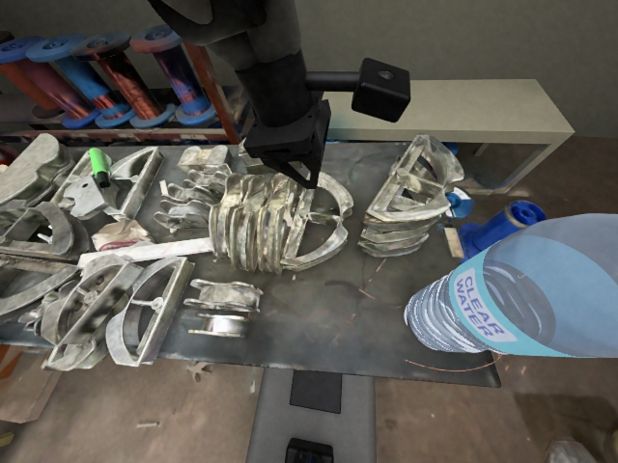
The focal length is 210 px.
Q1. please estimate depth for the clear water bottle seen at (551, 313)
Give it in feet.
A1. 0.3

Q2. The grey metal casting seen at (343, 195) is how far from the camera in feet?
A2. 1.2

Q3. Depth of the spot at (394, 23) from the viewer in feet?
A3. 4.4

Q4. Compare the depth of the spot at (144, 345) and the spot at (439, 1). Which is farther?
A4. spot at (439, 1)

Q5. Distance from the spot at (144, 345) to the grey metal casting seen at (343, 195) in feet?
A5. 1.2

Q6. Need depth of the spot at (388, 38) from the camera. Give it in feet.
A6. 4.6

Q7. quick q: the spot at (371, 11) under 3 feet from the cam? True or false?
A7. false

